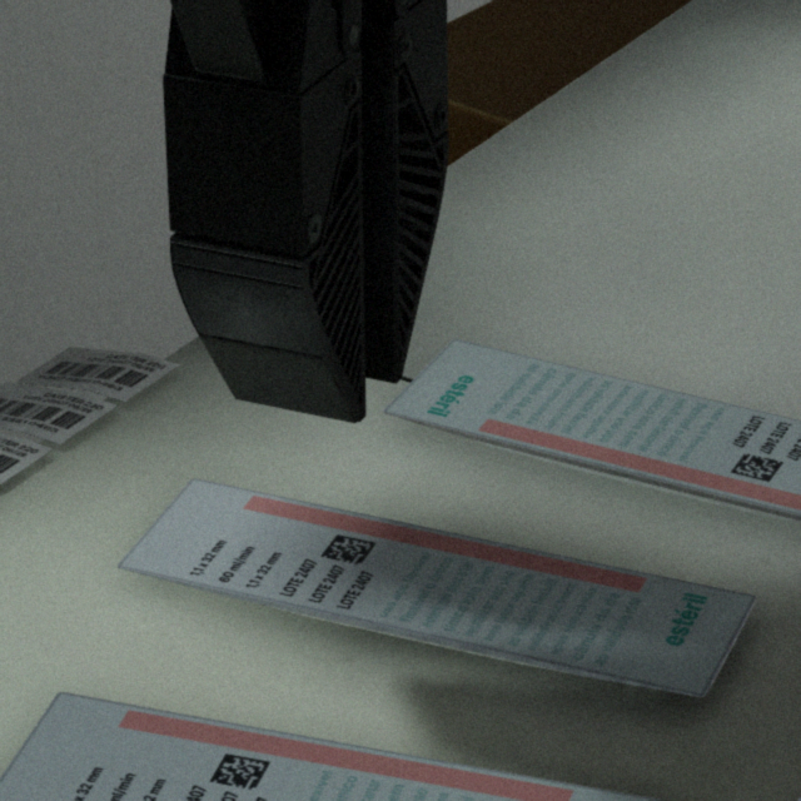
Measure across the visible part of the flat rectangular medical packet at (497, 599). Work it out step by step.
Real size ≈ 12.4 cm
Edges: (150, 527), (732, 649)
Size in the image = √((732 − 150)² + (649 − 527)²) = 595 px
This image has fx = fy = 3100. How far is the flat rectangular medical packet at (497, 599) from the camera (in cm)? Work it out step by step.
Distance from the camera = focal length × real size / size in the image = 3100 × 12.4 / 595 = 64.6 cm
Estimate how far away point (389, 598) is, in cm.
61.7
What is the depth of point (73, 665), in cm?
61.3
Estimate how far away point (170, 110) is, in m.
0.535
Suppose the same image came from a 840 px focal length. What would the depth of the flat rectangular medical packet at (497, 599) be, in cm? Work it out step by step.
Distance from the camera = focal length × real size / size in the image = 840 × 12.4 / 595 = 17.5 cm
